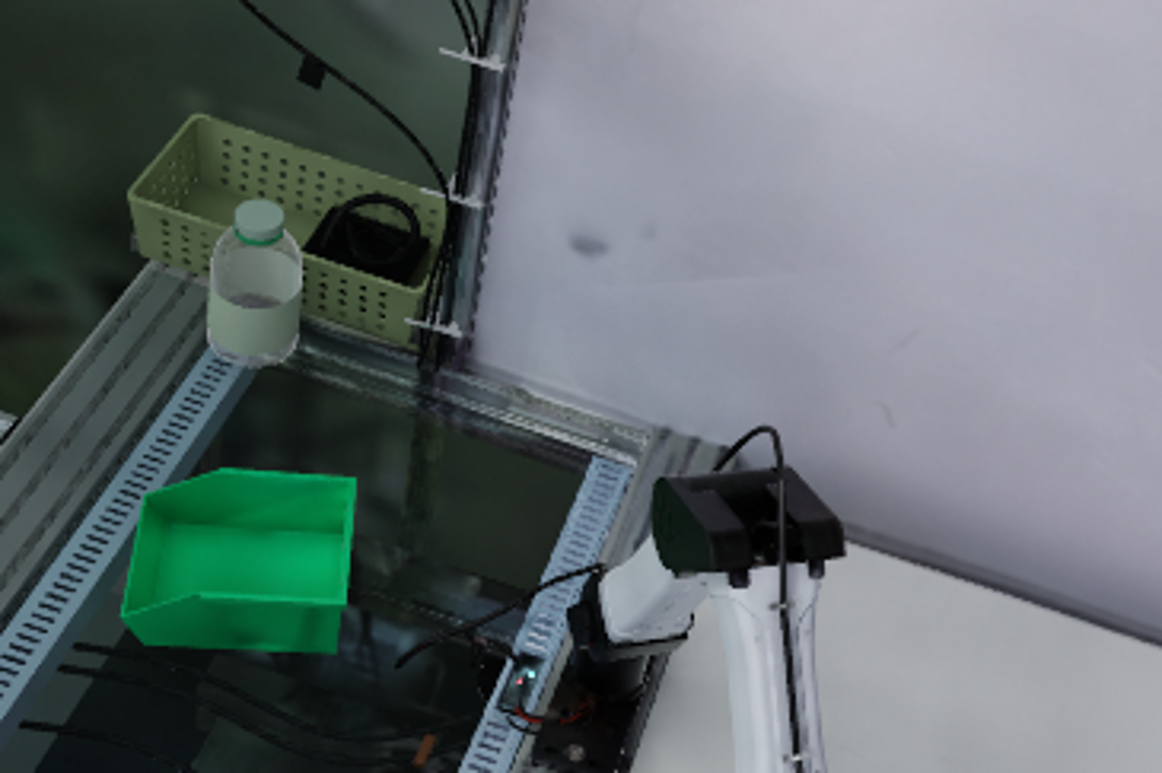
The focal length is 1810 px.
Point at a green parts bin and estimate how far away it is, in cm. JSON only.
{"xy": [259, 548], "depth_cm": 157.1}
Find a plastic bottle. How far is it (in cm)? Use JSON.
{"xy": [240, 316], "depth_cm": 166.3}
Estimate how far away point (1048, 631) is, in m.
1.734
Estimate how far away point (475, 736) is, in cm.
149.7
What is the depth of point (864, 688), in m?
1.632
